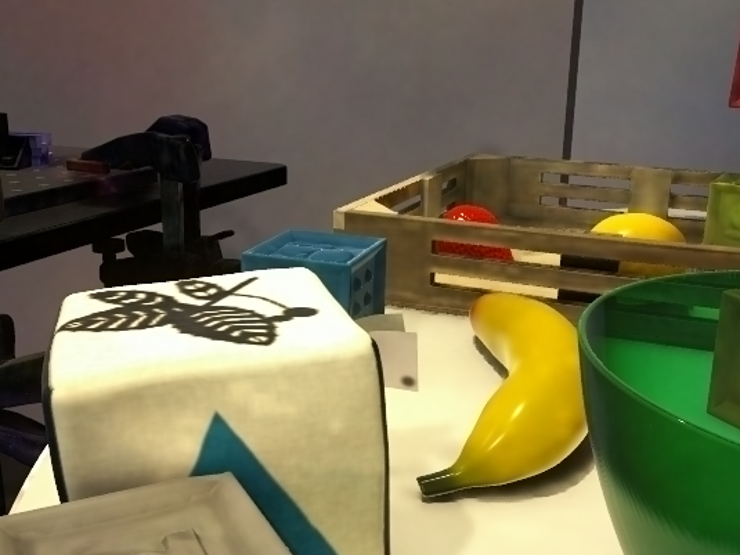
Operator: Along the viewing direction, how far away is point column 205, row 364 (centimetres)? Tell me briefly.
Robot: 20.8 cm or so.
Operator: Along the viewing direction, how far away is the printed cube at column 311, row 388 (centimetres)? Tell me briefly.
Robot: 21.4 cm or so.
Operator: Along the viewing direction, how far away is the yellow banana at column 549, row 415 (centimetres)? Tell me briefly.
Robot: 31.1 cm or so.
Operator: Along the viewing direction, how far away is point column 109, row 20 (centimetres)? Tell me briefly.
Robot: 165.8 cm or so.
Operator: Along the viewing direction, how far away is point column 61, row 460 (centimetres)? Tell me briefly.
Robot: 20.2 cm or so.
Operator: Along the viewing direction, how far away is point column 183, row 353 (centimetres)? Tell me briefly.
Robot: 20.9 cm or so.
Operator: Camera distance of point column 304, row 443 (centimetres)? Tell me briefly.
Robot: Roughly 21.5 cm.
